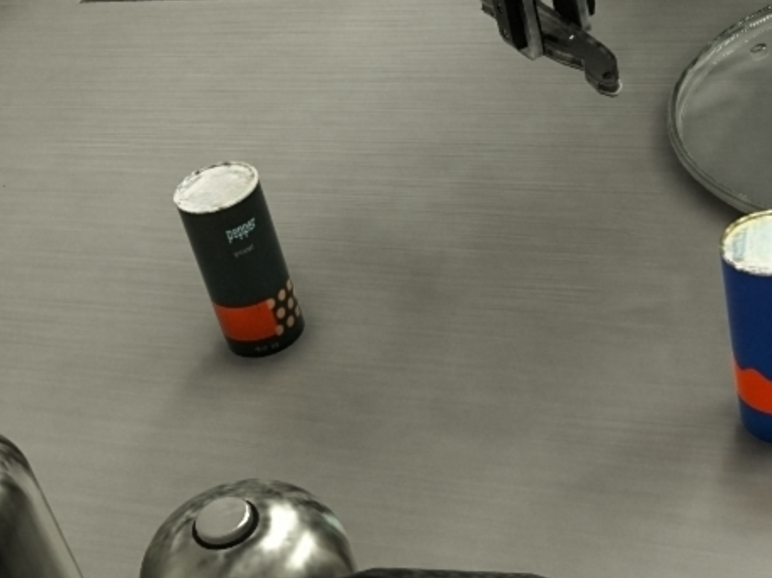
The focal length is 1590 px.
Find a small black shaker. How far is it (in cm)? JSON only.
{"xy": [246, 262], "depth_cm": 73.2}
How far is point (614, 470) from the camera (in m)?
0.648
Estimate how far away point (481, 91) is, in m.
0.916
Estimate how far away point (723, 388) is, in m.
0.671
